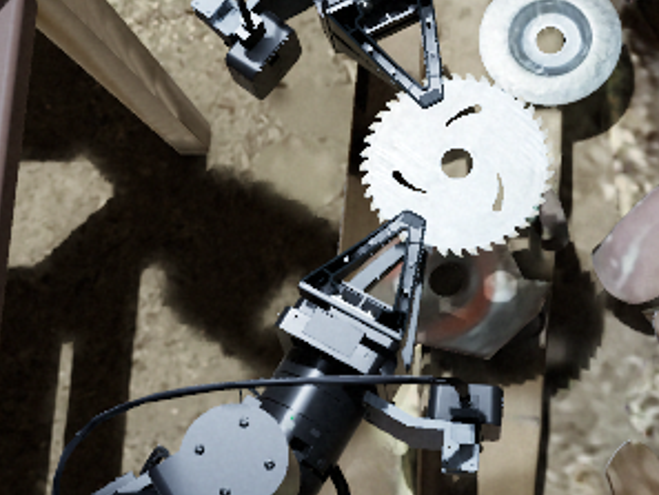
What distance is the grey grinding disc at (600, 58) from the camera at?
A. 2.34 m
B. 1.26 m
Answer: B.
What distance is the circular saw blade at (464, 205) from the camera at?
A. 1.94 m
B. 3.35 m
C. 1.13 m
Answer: C.
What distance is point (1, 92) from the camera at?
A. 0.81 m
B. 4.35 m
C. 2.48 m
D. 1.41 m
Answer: D.
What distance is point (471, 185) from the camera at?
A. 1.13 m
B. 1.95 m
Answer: A.
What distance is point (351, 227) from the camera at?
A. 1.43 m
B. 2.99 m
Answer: A.
